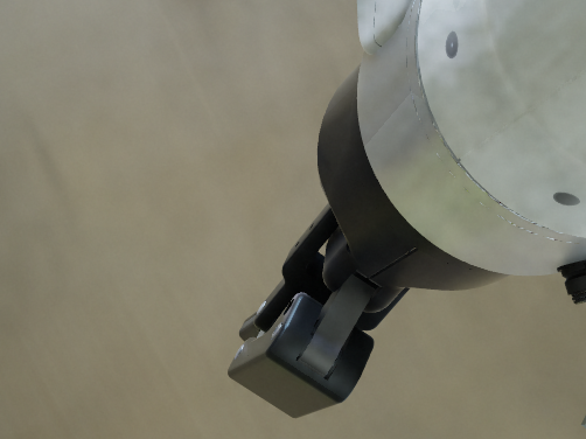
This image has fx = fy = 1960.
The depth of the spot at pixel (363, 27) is 49.9 centimetres.
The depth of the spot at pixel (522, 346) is 76.3 centimetres.
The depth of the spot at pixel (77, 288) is 77.4 centimetres.
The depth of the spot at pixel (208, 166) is 79.4 centimetres.
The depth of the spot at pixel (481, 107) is 44.4 centimetres.
